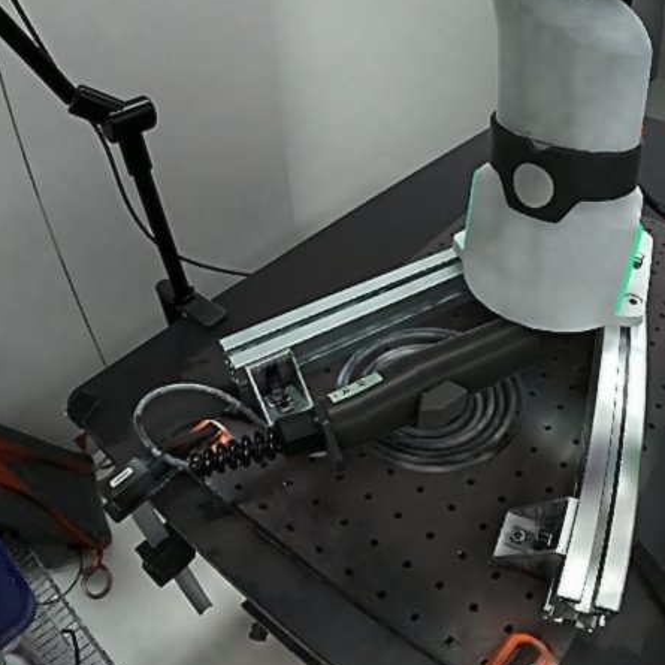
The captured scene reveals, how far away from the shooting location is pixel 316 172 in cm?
151.7

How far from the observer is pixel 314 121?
142.2 centimetres

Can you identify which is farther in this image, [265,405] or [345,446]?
[265,405]

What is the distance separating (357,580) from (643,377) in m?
0.254

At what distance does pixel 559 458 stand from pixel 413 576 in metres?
0.141

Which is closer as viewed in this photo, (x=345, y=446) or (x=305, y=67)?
(x=345, y=446)

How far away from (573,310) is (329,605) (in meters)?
0.270

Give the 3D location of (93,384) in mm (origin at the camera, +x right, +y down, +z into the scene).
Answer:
(-223, 49, 458)

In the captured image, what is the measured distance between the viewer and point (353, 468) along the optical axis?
36.6cm

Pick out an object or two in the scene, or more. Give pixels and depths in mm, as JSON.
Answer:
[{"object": "dark grey cylinder", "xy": [438, 392], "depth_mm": 351}]

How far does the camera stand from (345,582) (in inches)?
11.82

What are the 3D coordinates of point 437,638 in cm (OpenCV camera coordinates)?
(6.2, 17.7, 26.7)

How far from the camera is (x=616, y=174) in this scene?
0.308 meters

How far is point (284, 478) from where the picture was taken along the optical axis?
1.189 feet

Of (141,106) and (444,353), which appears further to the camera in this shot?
(141,106)

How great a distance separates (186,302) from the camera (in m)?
0.528

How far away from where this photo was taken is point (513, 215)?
0.360m

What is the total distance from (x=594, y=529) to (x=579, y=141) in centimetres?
23.7
